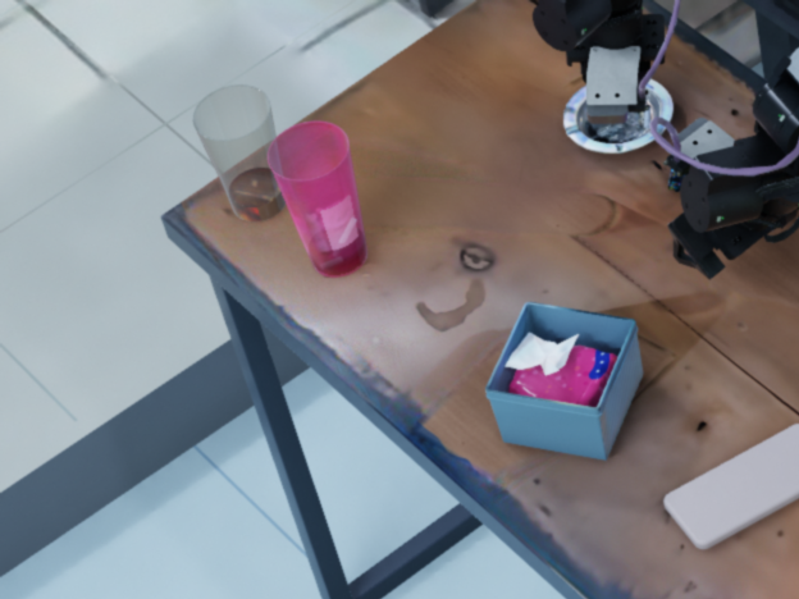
- I need the length of the pink plastic cup at (323, 200). Tell me briefly.
- The longest side of the pink plastic cup at (323, 200) is approximately 0.6 feet.
- Is the breadth of the pink plastic cup at (323, 200) smaller than 0.4 feet? True or false?
- true
